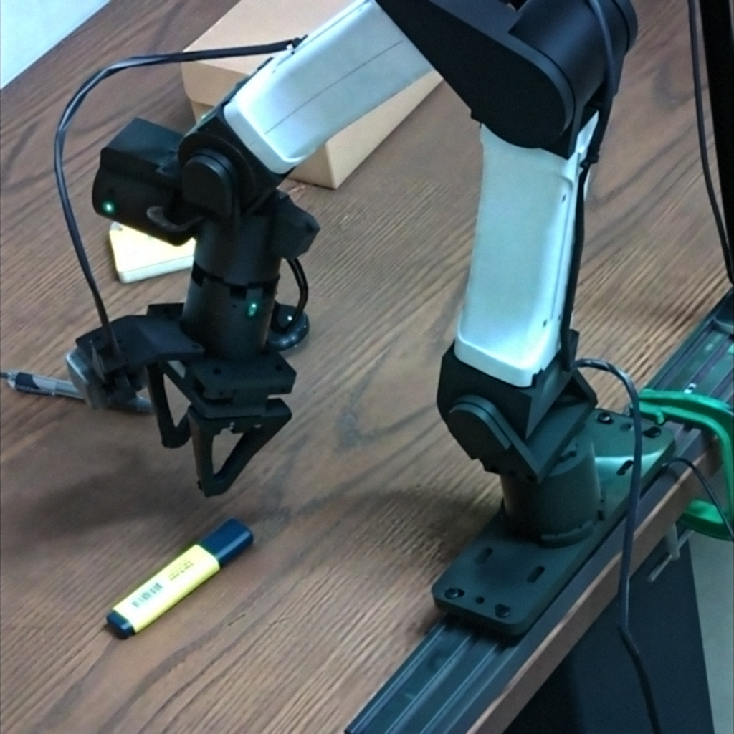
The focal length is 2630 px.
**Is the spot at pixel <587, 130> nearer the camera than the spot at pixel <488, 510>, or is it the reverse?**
Closer: the spot at pixel <587, 130>

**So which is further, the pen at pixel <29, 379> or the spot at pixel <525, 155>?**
The pen at pixel <29, 379> is more distant.

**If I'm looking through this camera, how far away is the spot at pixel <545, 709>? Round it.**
Maybe 2.2 meters.

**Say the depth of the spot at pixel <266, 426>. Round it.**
The spot at pixel <266, 426> sits about 1.7 meters away.

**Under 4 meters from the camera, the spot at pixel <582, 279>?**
Yes.

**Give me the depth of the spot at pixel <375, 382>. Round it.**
The depth is 1.9 meters.

